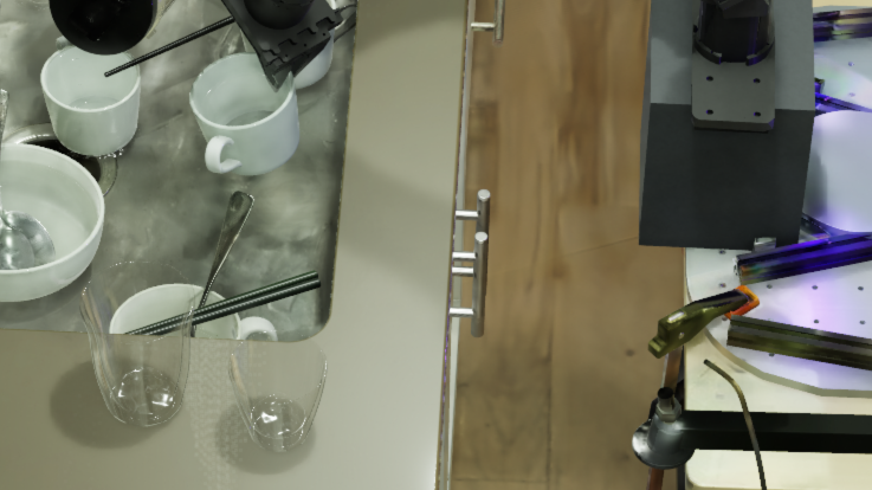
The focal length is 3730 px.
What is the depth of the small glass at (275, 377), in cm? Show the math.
True span ≈ 9.2 cm
Endpoints: (261, 447), (285, 330)
Apparent span = √((285 - 261)² + (447 - 330)²) = 119 px
Distance = focal length × true span / apparent span = 3730 × 9.2 / 119 = 288.4 cm
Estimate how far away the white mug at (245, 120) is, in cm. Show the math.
True span ≈ 10.6 cm
Endpoints: (237, 53), (252, 174)
Apparent span = √((252 - 237)² + (174 - 53)²) = 122 px
Distance = focal length × true span / apparent span = 3730 × 10.6 / 122 = 324.1 cm
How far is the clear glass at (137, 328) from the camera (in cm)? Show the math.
True span ≈ 13.2 cm
Endpoints: (137, 259), (137, 426)
Apparent span = 426 - 259 = 167 px
Distance = focal length × true span / apparent span = 3730 × 13.2 / 167 = 294.8 cm
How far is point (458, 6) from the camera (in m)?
3.221
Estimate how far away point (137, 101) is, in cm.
333.5
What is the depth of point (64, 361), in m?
2.937
